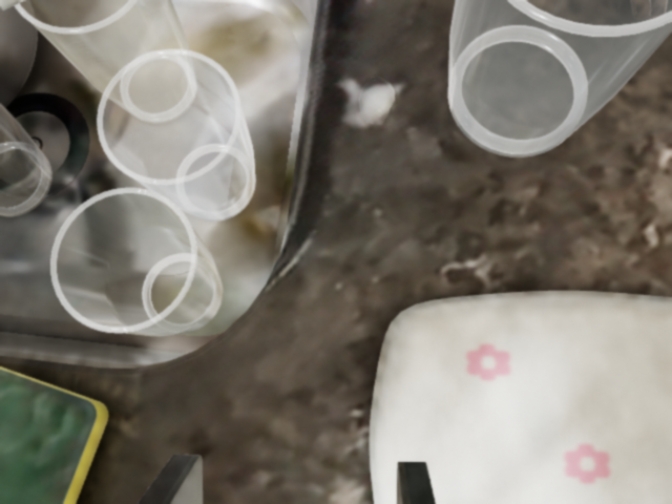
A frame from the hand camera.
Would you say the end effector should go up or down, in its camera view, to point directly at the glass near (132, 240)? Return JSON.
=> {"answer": "up"}
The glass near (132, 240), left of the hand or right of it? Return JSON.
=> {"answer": "left"}
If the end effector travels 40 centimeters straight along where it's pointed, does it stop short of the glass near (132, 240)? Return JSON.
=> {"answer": false}
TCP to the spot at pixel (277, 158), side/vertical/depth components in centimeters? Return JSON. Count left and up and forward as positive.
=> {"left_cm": 5.0, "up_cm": 8.9, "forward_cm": 33.8}
